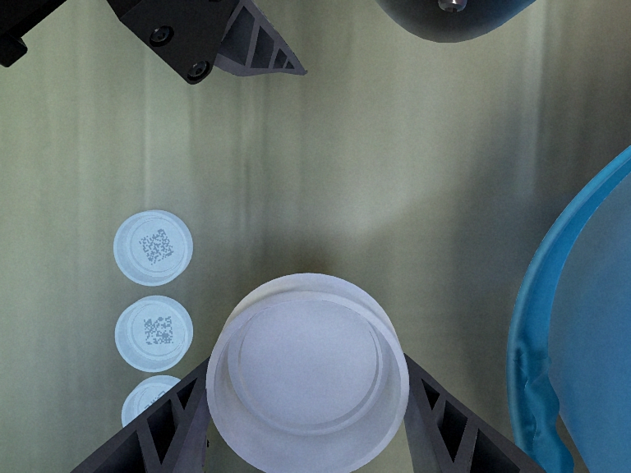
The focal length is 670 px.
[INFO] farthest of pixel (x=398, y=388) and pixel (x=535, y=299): Pixel (x=535, y=299)
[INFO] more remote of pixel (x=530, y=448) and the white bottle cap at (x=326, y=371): Pixel (x=530, y=448)
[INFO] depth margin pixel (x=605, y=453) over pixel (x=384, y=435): 6 cm
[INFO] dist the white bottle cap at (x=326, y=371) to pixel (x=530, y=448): 12 cm
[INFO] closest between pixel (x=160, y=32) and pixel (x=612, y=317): Pixel (x=160, y=32)
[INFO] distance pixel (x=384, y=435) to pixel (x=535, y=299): 11 cm
